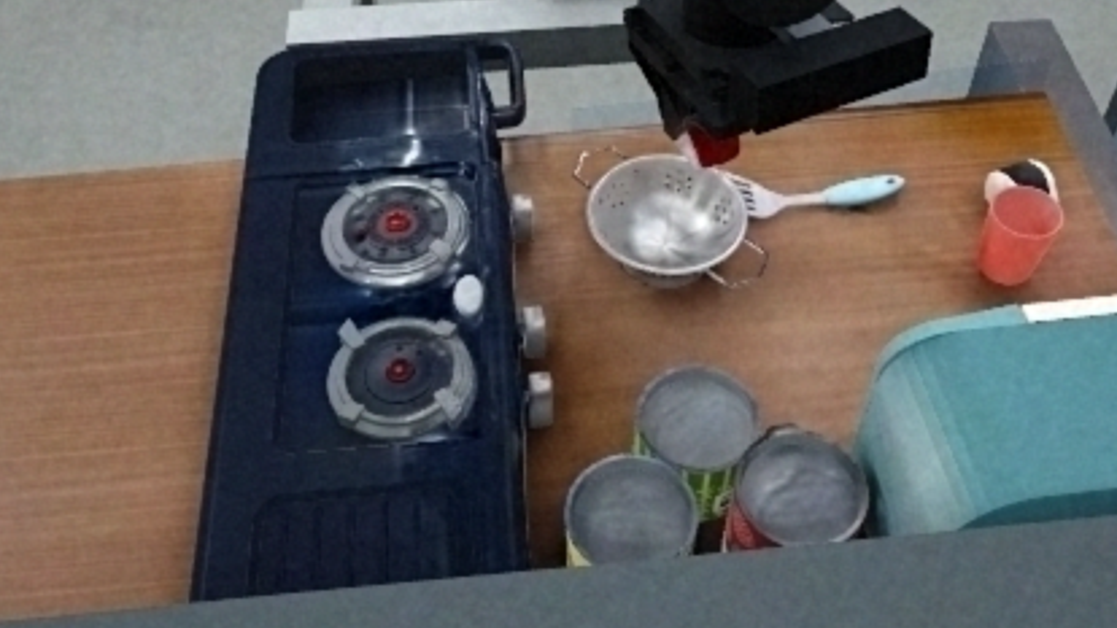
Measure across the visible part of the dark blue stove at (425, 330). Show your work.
Real span ≈ 17.8 cm
Edges: (227, 304), (544, 346)
Span in the image = sqrt((544 - 227)^2 + (346 - 304)^2) = 320 px
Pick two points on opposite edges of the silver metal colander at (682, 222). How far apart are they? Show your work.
Real span ≈ 9.8 cm
Edges: (585, 211), (746, 230)
Span in the image = sqrt((746 - 585)^2 + (230 - 211)^2) = 162 px
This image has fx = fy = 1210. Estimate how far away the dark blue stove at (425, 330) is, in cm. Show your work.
Depth = focal length * real span / span in the image = 1210 * 17.8 / 320 = 67.3 cm
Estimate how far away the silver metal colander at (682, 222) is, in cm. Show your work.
Depth = focal length * real span / span in the image = 1210 * 9.8 / 162 = 73.2 cm
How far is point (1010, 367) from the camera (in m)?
0.52
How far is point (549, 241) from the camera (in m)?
0.76
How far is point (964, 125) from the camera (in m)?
0.84
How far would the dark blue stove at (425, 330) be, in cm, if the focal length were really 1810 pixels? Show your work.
Depth = focal length * real span / span in the image = 1810 * 17.8 / 320 = 100.7 cm
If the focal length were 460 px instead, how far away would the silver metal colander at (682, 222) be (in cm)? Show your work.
Depth = focal length * real span / span in the image = 460 * 9.8 / 162 = 27.8 cm
